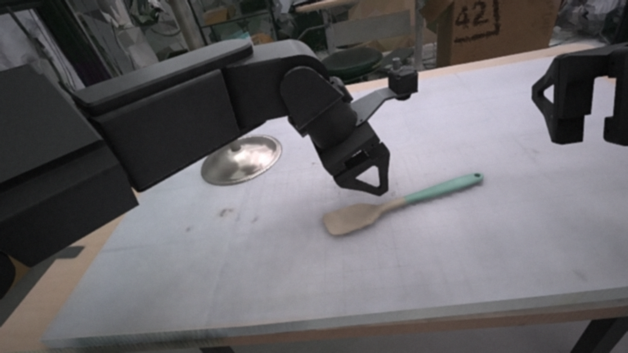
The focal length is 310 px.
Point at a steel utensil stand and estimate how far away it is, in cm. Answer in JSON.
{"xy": [239, 169], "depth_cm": 52.0}
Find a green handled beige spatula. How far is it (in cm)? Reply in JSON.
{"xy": [358, 214], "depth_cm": 39.1}
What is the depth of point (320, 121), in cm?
32.1
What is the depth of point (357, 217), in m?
0.388
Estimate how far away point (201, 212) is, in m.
0.467
